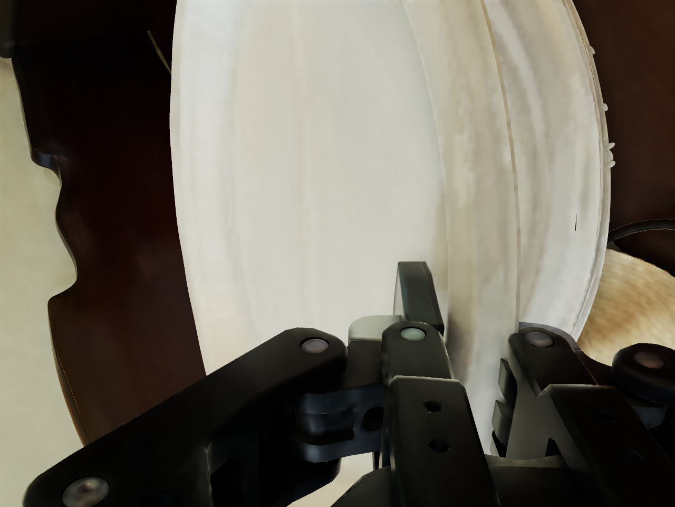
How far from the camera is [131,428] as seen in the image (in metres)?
0.10

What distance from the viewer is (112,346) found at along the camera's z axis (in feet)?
1.37

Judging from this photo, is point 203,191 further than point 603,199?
Yes

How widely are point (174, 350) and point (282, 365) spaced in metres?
0.34

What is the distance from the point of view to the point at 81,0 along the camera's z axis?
475 millimetres

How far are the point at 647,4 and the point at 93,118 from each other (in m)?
0.38

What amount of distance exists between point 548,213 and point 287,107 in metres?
0.10

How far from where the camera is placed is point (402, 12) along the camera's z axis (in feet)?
0.57

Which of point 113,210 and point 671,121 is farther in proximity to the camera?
point 113,210

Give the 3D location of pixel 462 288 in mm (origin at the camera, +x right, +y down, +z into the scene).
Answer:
(25, 7, 135)

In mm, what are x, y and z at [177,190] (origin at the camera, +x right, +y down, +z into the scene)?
(-81, -32, 341)

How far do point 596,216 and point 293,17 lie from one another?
0.12 meters

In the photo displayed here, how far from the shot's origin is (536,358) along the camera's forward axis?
11.9 centimetres

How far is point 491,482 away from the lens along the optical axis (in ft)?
0.27

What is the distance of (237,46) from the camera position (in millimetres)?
291

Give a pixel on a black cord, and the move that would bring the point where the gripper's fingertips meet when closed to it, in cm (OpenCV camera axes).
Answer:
(633,227), offset (8.4, -2.1, 7.9)

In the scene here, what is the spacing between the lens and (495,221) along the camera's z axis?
12.7 cm
